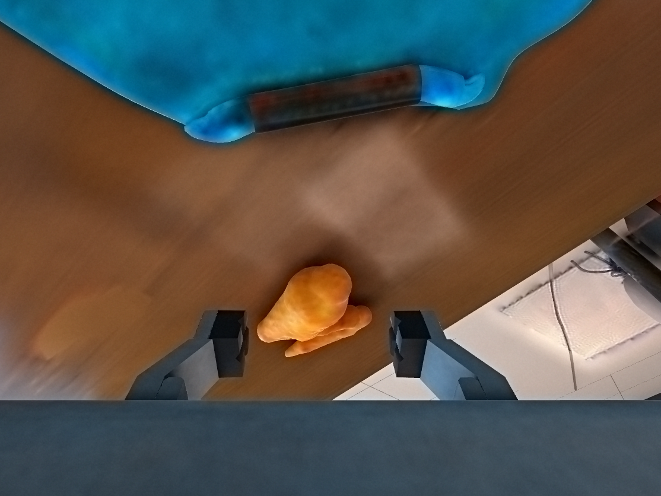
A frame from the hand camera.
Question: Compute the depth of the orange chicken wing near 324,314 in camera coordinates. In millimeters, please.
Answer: Estimated at 155 mm.

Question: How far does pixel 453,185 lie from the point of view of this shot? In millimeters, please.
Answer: It's 158 mm away.

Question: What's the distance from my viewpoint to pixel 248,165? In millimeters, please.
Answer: Around 130 mm.

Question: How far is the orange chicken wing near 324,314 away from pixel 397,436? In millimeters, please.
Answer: Estimated: 75 mm.

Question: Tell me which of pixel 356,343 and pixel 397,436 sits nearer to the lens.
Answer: That's pixel 397,436.

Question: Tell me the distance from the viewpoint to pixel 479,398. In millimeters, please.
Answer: It's 103 mm away.

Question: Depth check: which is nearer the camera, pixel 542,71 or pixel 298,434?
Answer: Pixel 298,434 sits closer.

